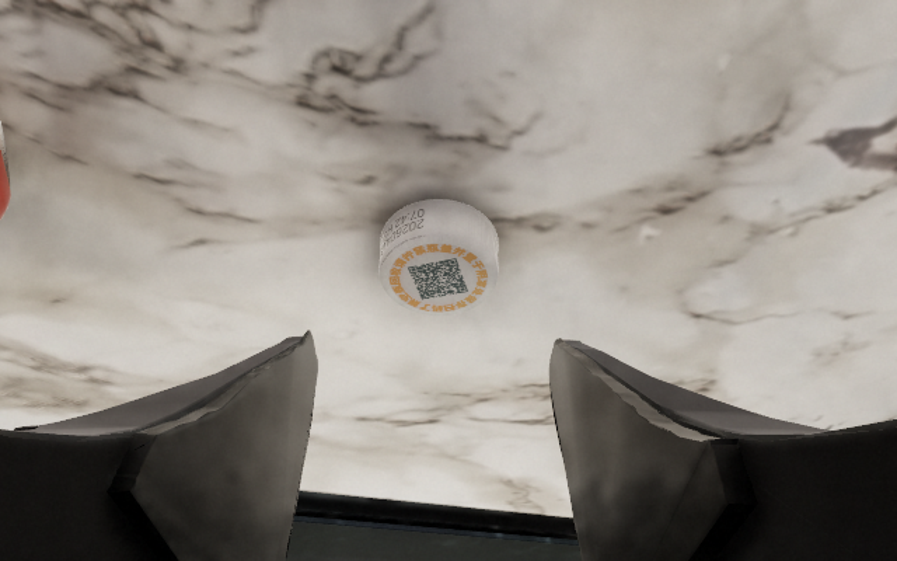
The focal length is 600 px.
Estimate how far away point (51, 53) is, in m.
0.120
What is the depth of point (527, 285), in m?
0.167
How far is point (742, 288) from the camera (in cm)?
16.8
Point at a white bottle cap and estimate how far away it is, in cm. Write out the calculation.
Position in the image: (432, 258)
Endpoints: (380, 257), (497, 257)
Size in pixels = 497 - 380 = 117 px
True size ≈ 2.8 cm
Distance = focal length × true size / size in pixels = 600 × 2.8 / 117 = 14.4 cm
